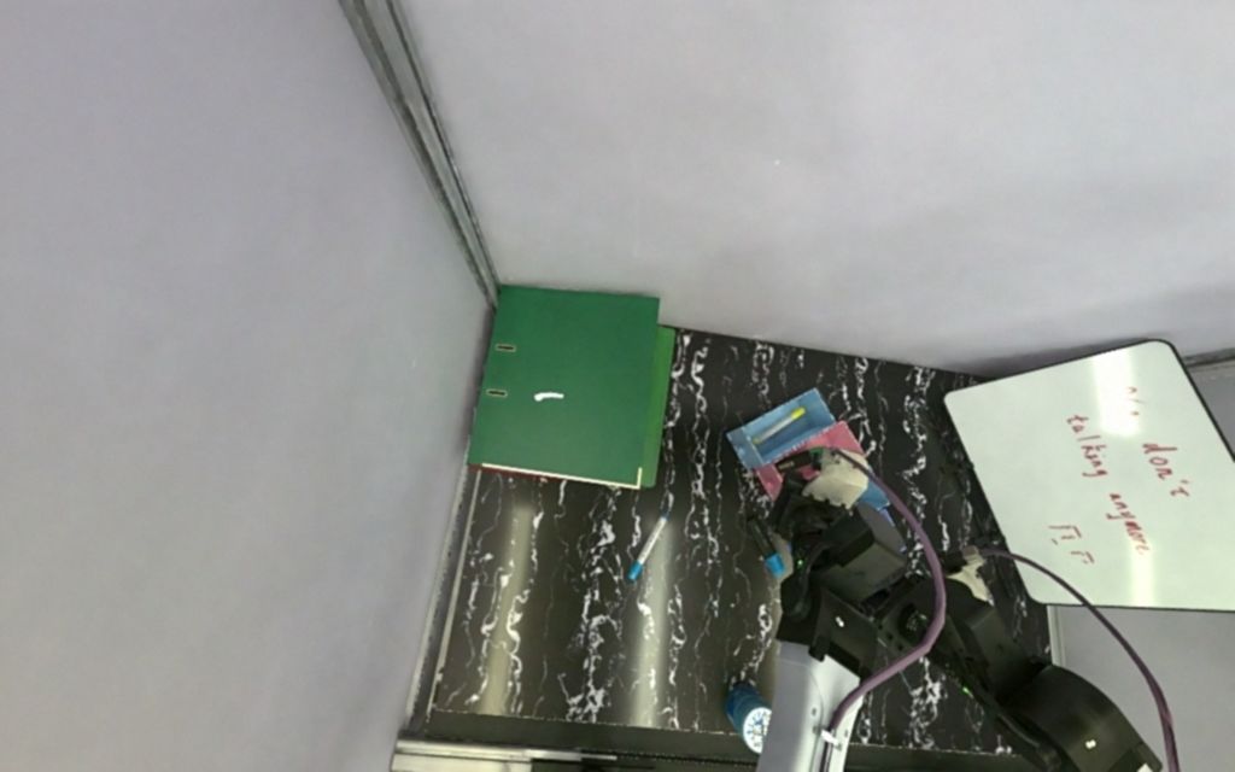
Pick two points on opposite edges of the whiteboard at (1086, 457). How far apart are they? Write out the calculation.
Real span ~ 42.7 cm
Edges: (1062, 360), (1124, 609)
Span in the image = sqrt((1124 - 1062)**2 + (609 - 360)**2) = 257 px
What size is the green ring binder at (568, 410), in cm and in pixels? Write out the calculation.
Real span ~ 31.9 cm
Edges: (559, 479), (584, 292)
Span in the image = sqrt((584 - 559)**2 + (479 - 292)**2) = 189 px
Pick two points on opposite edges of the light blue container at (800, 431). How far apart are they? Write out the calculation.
Real span ~ 19.1 cm
Edges: (737, 454), (826, 406)
Span in the image = sqrt((826 - 737)**2 + (454 - 406)**2) = 101 px
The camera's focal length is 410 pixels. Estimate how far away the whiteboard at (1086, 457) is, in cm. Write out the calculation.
Depth = focal length * real span / span in the image = 410 * 42.7 / 257 = 68.1 cm
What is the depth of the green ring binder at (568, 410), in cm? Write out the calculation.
Depth = focal length * real span / span in the image = 410 * 31.9 / 189 = 69.2 cm
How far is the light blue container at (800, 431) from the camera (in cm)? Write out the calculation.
Depth = focal length * real span / span in the image = 410 * 19.1 / 101 = 77.5 cm
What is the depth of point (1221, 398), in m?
0.670
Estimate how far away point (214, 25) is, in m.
0.196
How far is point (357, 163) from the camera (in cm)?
31.9
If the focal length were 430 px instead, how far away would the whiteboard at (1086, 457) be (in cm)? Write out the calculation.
Depth = focal length * real span / span in the image = 430 * 42.7 / 257 = 71.4 cm
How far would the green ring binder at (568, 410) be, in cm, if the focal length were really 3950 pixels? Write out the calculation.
Depth = focal length * real span / span in the image = 3950 * 31.9 / 189 = 666.7 cm
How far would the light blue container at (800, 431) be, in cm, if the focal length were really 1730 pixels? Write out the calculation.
Depth = focal length * real span / span in the image = 1730 * 19.1 / 101 = 327.2 cm
